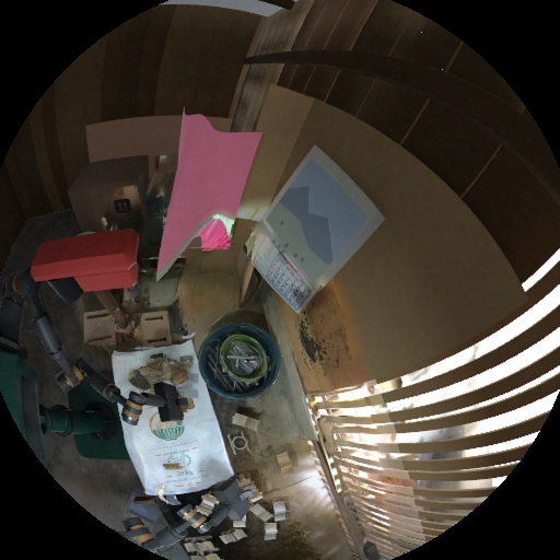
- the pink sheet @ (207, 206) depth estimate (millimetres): 915
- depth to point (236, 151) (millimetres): 707
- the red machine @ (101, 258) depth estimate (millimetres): 341
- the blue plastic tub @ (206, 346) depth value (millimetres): 866
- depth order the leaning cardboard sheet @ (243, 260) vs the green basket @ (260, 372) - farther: leaning cardboard sheet
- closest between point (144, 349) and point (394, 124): point (394, 124)
